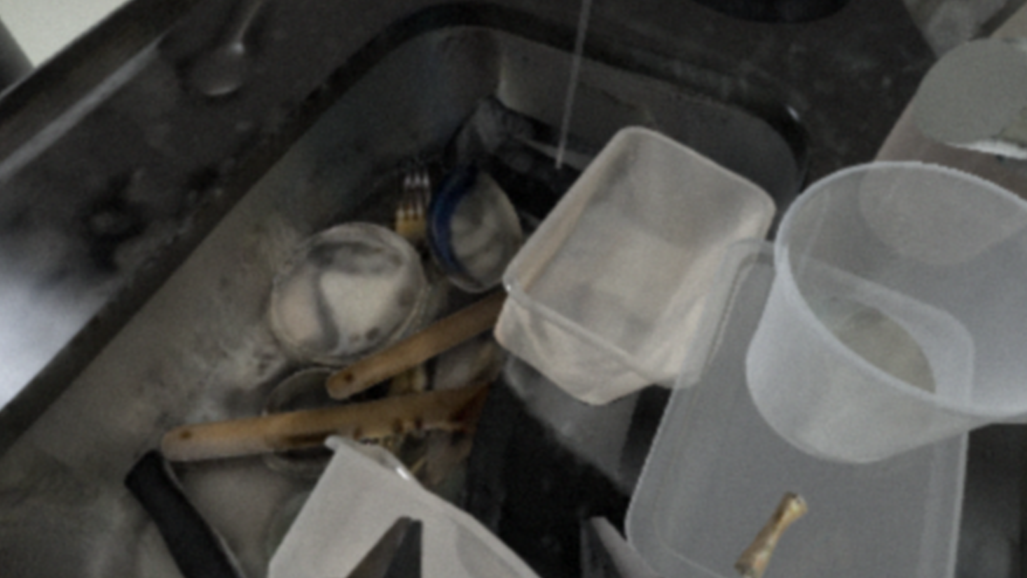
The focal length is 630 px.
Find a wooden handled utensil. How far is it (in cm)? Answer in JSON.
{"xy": [204, 448], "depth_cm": 36.3}
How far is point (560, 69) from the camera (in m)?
0.473
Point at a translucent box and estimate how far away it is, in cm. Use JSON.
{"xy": [660, 228], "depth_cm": 45.3}
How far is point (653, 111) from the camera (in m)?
0.466
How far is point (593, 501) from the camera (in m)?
0.366
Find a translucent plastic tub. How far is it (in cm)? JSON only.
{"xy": [960, 272], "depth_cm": 26.7}
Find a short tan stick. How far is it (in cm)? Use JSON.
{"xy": [749, 560], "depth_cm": 24.7}
